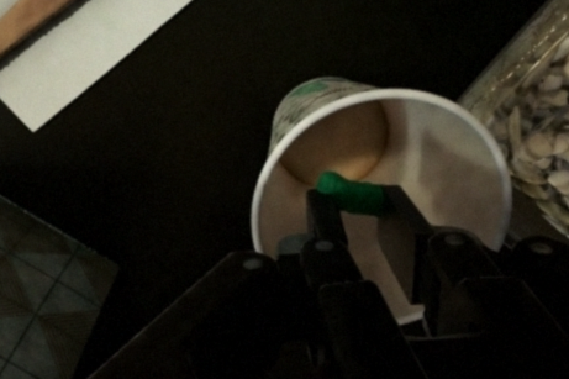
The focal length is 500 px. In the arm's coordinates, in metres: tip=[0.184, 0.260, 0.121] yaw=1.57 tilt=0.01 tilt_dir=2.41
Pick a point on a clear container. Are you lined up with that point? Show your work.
Clear container: at (510, 74)
Spot straight below the gripper: (310, 131)
Offset right in the image ≈ 0.075 m
Offset up in the image ≈ 0.035 m
Image right, in the arm's axes = (cos(yaw), sin(yaw)) = (cos(1.57), sin(1.57)) = (0.001, 1.000)
Image up, in the arm's axes = (-sin(yaw), cos(yaw)) = (-1.000, 0.001)
Move = offset right · image right + offset up · image up = 0.075 · (0.001, 1.000) + 0.035 · (-1.000, 0.001) = (-0.035, 0.075) m
Target = tip + move = (0.184, 0.260) + (-0.035, 0.075) = (0.149, 0.335) m
Distance to move = √((-0.035)² + 0.075²) = 0.083 m
Lined up (within 0.02 m)? 0.083 ≥ 0.02, so no
